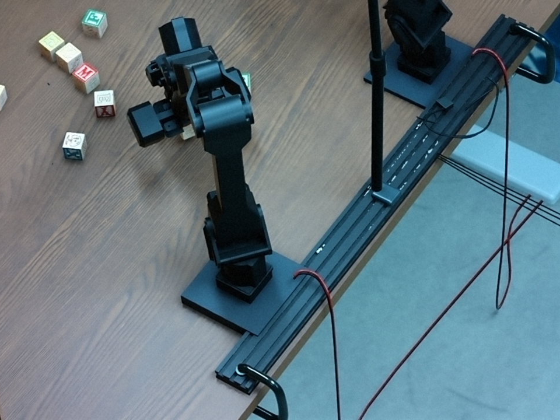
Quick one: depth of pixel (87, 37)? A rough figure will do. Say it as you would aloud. Fifteen feet
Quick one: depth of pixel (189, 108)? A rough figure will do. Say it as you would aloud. Thirteen feet
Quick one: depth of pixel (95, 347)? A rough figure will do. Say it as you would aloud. Fourteen feet
